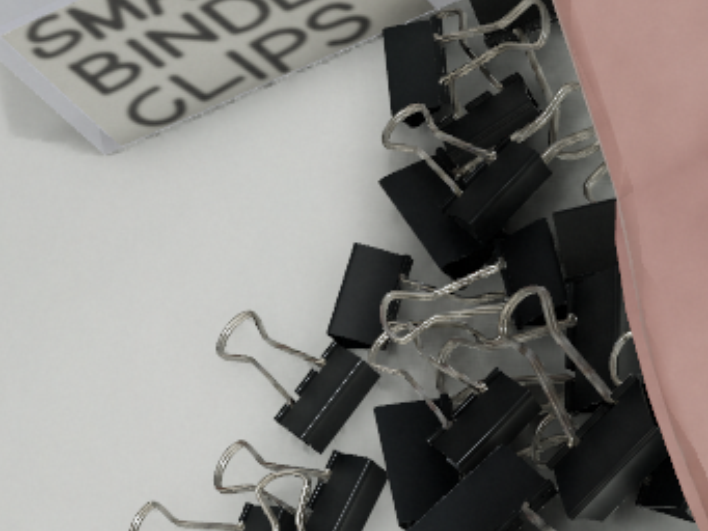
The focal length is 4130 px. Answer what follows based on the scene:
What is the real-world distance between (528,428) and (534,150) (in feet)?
0.171

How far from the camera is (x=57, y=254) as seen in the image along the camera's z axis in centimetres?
82.7

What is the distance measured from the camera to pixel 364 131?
2.646 ft

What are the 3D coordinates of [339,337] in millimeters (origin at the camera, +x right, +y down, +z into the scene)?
(-3, 14, 785)

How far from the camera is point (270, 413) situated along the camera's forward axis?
789mm

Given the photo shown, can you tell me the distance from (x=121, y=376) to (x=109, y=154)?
50 millimetres

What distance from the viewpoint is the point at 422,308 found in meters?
0.784

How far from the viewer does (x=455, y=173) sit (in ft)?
2.574

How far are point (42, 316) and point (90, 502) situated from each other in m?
0.044

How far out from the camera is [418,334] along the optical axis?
76.9 centimetres

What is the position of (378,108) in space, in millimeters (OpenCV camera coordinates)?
(5, -31, 807)

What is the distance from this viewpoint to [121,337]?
811 mm

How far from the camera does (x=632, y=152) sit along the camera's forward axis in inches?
12.72

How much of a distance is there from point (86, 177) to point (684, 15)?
1.685 feet

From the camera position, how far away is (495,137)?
2.579 feet

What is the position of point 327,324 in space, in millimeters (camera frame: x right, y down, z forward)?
(-5, 11, 792)
